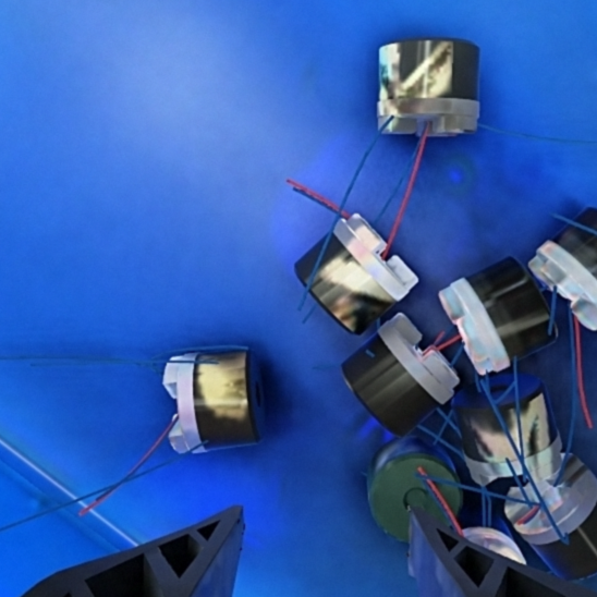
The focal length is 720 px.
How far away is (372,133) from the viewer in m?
0.15

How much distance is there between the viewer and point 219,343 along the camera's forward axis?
0.16m

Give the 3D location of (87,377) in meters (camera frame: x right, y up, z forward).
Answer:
(-0.045, -0.017, 0.160)

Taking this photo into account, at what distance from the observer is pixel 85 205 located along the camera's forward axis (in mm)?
154

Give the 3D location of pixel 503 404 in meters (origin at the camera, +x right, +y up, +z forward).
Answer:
(0.040, -0.020, 0.138)

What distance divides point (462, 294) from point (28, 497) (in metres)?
0.10

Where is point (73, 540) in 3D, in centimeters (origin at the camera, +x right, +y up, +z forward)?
(-4.7, -5.1, 16.0)

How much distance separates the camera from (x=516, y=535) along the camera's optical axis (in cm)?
16.2

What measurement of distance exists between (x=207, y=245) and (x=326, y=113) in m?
0.04

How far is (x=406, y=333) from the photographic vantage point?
144 mm

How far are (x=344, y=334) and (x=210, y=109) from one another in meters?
0.06

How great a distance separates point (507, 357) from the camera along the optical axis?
138mm

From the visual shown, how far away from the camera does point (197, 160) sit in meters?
0.15

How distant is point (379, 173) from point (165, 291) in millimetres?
52

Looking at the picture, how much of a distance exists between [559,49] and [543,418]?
2.98 inches

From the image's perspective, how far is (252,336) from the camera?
157mm

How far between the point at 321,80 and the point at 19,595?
11.7cm

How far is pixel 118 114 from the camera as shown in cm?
15.0
